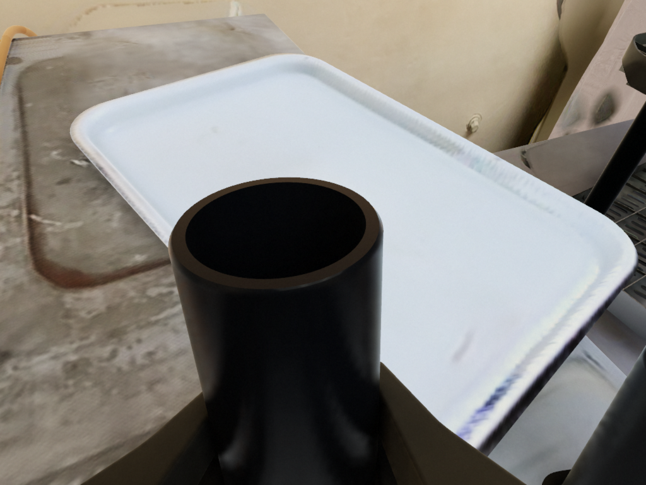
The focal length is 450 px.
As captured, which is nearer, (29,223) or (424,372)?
(424,372)

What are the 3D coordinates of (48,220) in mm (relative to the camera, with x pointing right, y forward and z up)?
(-171, 284, 14)

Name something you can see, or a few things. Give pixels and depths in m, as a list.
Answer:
- black tube (299, 415): 0.065 m

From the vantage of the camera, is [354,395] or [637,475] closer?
[354,395]

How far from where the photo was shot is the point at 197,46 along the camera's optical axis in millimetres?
478

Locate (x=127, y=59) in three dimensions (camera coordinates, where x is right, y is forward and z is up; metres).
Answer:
(-0.192, 0.444, 0.179)

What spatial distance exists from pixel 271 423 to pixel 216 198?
0.035 m

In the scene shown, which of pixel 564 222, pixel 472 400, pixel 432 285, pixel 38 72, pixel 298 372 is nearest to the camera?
pixel 298 372

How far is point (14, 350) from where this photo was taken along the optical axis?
22.1 centimetres

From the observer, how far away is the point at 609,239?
29.2cm

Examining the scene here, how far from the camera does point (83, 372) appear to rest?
218 mm

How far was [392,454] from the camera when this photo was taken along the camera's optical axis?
0.242 feet

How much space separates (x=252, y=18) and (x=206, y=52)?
13.1 centimetres

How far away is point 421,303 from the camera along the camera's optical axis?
25.5 cm

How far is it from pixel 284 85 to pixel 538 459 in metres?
0.353

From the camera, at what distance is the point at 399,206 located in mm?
313

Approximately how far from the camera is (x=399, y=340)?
0.237 m

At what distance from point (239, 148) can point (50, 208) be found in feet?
0.438
